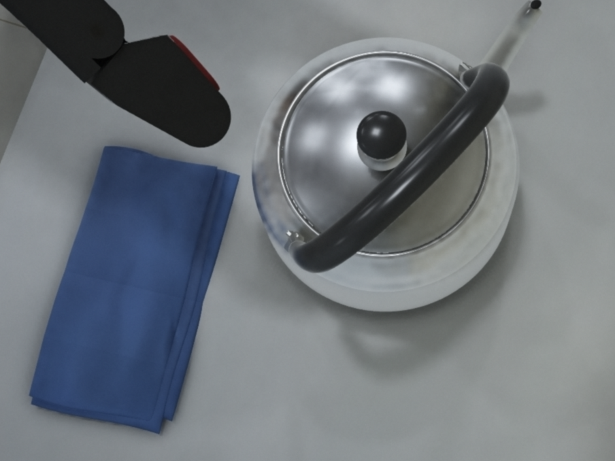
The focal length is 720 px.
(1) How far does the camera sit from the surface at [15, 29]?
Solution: 154.3 centimeters
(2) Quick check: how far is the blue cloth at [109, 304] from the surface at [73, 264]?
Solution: 3.8 centimeters
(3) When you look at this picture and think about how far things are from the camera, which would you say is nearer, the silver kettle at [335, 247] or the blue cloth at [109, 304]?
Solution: the silver kettle
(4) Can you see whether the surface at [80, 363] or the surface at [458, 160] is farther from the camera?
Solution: the surface at [80, 363]
